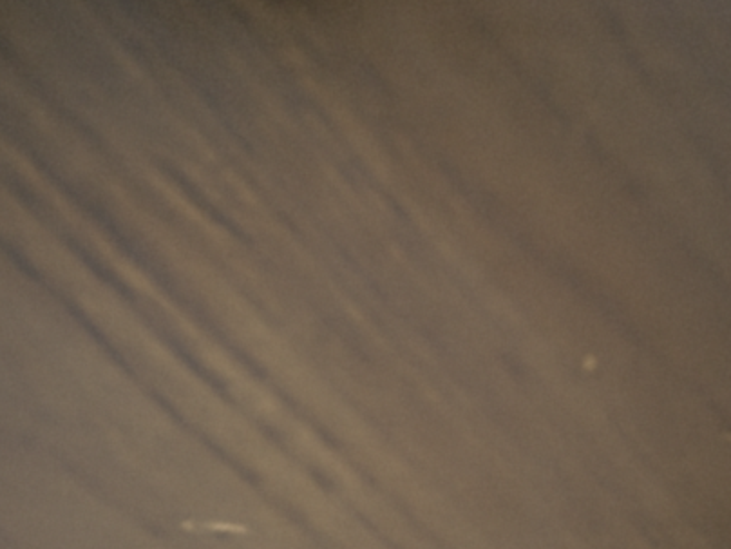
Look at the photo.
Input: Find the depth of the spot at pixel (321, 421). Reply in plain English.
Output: About 16.0 cm.
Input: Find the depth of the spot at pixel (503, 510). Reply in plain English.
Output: About 16.7 cm.
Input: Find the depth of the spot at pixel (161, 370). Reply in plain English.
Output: About 15.7 cm.
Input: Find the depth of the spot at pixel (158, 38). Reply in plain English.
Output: About 13.6 cm.
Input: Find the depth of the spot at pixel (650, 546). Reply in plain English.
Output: About 17.0 cm.
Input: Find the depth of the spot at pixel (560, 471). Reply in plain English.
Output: About 16.4 cm.
